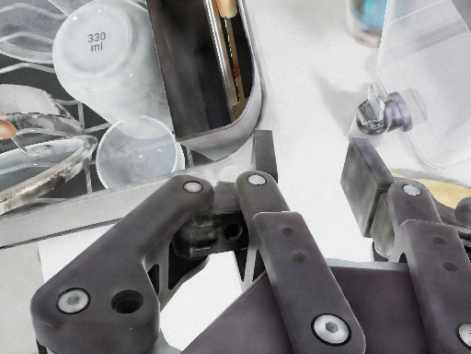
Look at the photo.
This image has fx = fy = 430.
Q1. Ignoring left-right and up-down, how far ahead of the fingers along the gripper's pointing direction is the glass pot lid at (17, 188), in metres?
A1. The glass pot lid at (17, 188) is 0.075 metres ahead.

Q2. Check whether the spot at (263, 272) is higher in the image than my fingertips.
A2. No.

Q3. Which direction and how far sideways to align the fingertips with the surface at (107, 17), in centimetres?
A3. Looks like 11.5 centimetres to the left.

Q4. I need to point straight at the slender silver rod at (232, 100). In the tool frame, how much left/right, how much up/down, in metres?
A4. To line the gripper up with the slender silver rod at (232, 100) in its own frame, it should move 0.031 metres to the left and 0.026 metres down.

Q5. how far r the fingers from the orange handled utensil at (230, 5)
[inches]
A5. Close to 5.6 inches.

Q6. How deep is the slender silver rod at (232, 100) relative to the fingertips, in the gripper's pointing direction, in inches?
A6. About 5.4 inches.

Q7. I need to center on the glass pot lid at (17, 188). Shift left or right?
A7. That's left.

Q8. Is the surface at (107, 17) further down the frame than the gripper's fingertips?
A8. No.

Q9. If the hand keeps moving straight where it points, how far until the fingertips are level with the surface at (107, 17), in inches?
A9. Estimated 5.8 inches.

